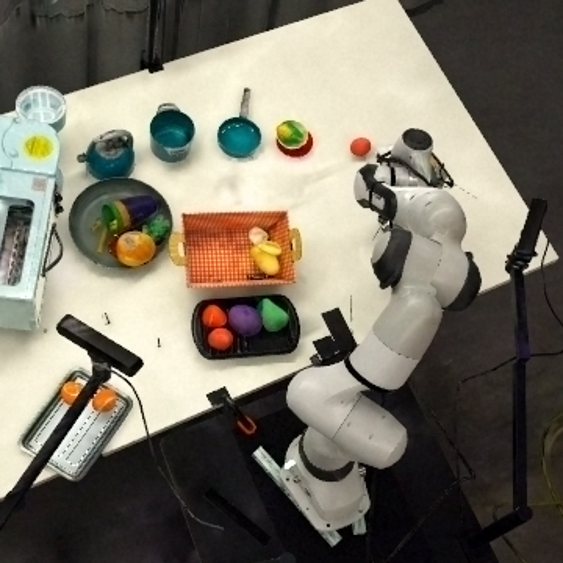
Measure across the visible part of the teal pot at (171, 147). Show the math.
True size ~ 11.8 cm
Edge pixels: (150, 132), (195, 132)
Size in the image = 195 - 150 = 45 px
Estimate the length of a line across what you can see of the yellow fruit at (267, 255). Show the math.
True size ~ 10.9 cm
Edge pixels: (248, 236), (279, 267)
Size in the image = sqrt((279 - 248)**2 + (267 - 236)**2) = 44 px
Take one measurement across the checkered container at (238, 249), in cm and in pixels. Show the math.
True size ~ 31.5 cm
Edge pixels: (168, 249), (301, 249)
Size in the image = 301 - 168 = 133 px
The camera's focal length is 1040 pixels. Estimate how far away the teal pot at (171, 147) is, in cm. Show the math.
Depth = focal length * true size / size in the image = 1040 * 11.8 / 45 = 272.7 cm
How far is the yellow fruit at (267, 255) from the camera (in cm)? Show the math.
Depth = focal length * true size / size in the image = 1040 * 10.9 / 44 = 257.6 cm
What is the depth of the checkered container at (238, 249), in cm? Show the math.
Depth = focal length * true size / size in the image = 1040 * 31.5 / 133 = 246.3 cm
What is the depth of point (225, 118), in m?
2.738
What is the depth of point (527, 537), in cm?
319.4
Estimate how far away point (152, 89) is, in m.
2.739
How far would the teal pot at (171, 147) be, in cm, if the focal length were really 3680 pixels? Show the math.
Depth = focal length * true size / size in the image = 3680 * 11.8 / 45 = 965.0 cm
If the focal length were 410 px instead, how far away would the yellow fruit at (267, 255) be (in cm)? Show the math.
Depth = focal length * true size / size in the image = 410 * 10.9 / 44 = 101.6 cm
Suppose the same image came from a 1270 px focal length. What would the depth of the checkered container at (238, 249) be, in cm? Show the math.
Depth = focal length * true size / size in the image = 1270 * 31.5 / 133 = 300.8 cm
